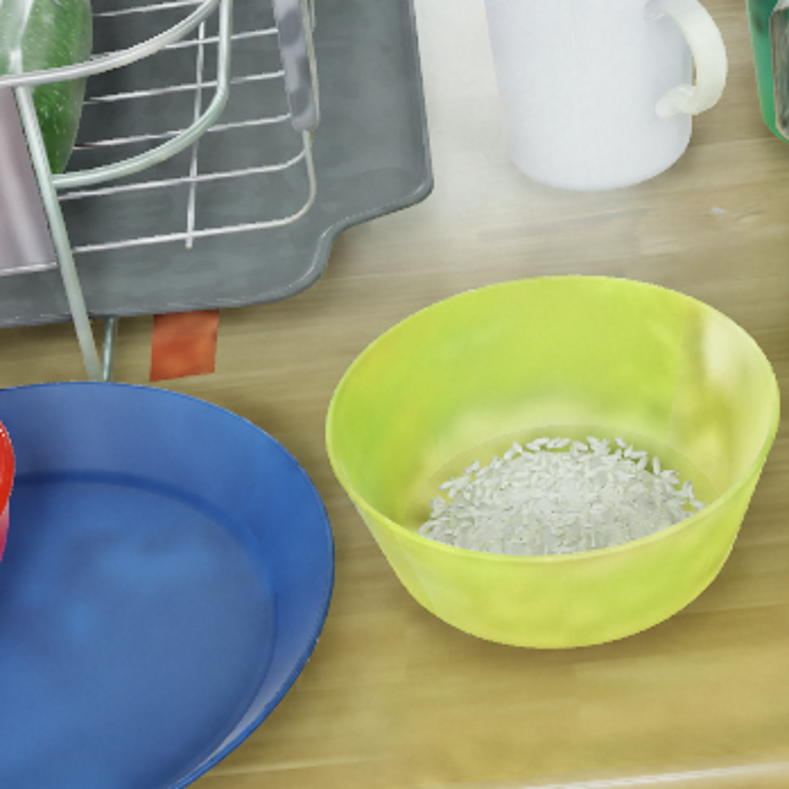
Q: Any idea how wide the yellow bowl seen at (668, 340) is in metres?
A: About 0.118 metres.
